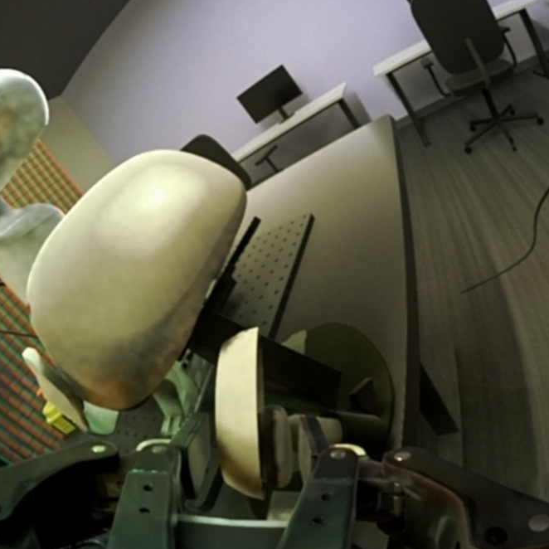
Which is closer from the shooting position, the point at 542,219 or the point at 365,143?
the point at 365,143

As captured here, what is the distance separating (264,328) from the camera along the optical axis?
0.37m

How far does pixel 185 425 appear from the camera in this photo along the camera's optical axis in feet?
0.38

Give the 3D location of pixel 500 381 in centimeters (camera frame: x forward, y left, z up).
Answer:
(88.8, -72.9, -36.3)

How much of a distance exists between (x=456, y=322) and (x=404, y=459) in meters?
1.30

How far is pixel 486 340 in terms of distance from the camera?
1.03 metres

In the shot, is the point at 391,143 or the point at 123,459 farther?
the point at 391,143

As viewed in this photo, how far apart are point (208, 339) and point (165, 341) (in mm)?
91

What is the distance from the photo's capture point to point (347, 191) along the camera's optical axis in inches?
21.35

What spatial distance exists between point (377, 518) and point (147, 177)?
18.7cm

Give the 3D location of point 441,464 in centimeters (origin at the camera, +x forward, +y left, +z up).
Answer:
(7.4, -4.5, -5.2)

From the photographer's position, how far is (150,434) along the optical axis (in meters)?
0.34

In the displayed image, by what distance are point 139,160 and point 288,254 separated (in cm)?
31.3

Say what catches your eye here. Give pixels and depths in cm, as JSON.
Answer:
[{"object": "white curved disc", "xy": [264, 449], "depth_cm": 15.4}]

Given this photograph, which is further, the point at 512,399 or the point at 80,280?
the point at 512,399

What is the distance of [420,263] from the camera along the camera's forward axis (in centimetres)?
156.1

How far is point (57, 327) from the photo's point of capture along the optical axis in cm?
11.5

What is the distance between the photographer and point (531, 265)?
1.08m
